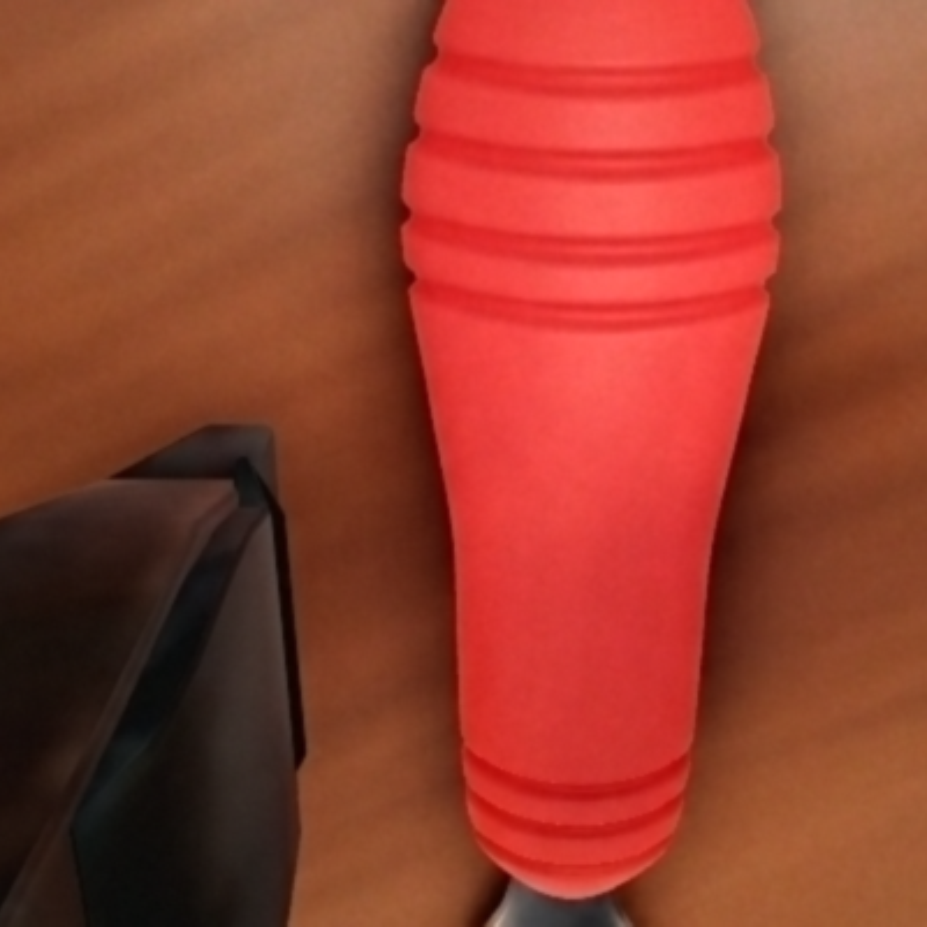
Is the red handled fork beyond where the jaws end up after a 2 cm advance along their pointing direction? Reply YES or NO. NO.
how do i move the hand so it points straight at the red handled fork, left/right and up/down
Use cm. left 0.7 and up 2.9
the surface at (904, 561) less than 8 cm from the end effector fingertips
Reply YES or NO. YES.
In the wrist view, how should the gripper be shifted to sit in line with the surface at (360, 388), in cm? left 2.2 and up 0.6
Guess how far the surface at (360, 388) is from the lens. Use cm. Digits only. 11.1
